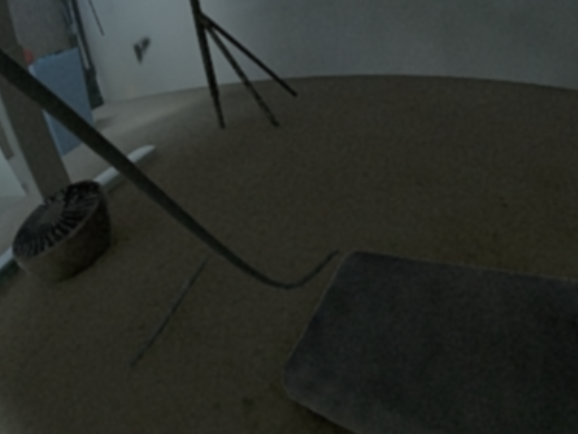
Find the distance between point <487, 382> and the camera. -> Roughly 8.9in from the viewpoint.
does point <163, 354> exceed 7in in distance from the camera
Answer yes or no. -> Yes.
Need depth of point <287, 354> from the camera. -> Around 13.8in.
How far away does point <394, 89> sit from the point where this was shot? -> 43.1in or so.
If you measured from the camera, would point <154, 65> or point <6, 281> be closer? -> It's point <6, 281>.
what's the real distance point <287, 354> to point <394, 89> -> Best guess: 38.8in.
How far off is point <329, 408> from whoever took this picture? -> It's about 10.0in away.
